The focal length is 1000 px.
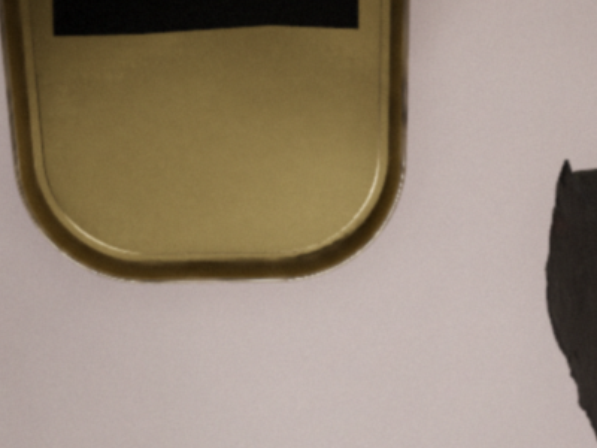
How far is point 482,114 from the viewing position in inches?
7.54

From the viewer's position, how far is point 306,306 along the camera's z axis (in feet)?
0.666

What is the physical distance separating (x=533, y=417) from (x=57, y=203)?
11.5cm

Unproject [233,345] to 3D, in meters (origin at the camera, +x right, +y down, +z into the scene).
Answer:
(-0.013, 0.025, 0.205)

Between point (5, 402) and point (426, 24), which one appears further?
point (5, 402)

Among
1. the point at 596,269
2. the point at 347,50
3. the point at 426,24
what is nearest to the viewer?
the point at 596,269

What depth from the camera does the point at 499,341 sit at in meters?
0.206

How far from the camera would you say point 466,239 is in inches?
7.84

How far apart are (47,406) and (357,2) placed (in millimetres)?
116

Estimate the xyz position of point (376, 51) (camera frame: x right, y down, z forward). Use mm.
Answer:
(11, -24, 140)

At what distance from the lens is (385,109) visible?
143 millimetres

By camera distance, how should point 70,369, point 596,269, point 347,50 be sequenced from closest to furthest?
point 596,269 → point 347,50 → point 70,369

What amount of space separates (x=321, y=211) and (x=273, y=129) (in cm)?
1.4

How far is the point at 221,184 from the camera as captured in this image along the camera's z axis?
0.478 feet

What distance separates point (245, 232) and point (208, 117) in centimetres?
1.8

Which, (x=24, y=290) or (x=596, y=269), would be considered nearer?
(x=596, y=269)

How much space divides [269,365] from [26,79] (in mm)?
89

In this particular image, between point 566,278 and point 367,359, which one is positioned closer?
point 566,278

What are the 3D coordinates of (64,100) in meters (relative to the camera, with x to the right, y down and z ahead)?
(-0.033, -0.017, 0.142)

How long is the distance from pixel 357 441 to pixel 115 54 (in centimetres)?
10.8

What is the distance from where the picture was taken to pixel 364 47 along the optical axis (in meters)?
0.140

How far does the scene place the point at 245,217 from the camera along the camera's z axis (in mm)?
147

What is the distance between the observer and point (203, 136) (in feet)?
0.471
